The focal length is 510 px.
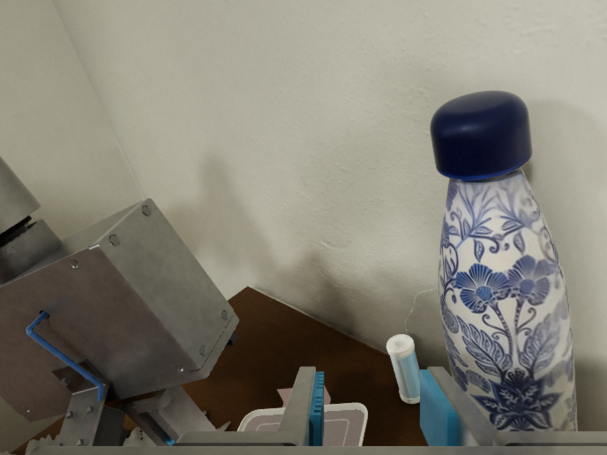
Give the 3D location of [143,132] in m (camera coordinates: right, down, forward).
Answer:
(-0.215, -0.128, 0.707)

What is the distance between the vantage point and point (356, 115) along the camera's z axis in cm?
37.4

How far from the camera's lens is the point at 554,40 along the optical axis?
24.3 cm

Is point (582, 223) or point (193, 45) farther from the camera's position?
point (193, 45)

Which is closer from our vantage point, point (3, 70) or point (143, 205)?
point (143, 205)

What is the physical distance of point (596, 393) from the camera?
12.96 inches

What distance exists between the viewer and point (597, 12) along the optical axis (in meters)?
0.223

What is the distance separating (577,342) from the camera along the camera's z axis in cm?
32.1

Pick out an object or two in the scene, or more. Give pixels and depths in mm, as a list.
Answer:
- pale blue thread spool (411,386): 426 mm

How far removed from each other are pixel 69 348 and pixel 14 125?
561 mm

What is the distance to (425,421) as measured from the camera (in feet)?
0.575

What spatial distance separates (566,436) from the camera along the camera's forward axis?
0.345 feet

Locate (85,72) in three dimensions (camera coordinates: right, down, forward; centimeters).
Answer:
(-31.3, -22.3, 75.9)

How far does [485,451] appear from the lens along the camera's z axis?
0.092 m

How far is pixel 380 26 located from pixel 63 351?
0.852 feet

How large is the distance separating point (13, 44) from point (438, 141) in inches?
26.30

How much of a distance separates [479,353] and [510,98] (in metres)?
0.137

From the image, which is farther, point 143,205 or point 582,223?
point 582,223
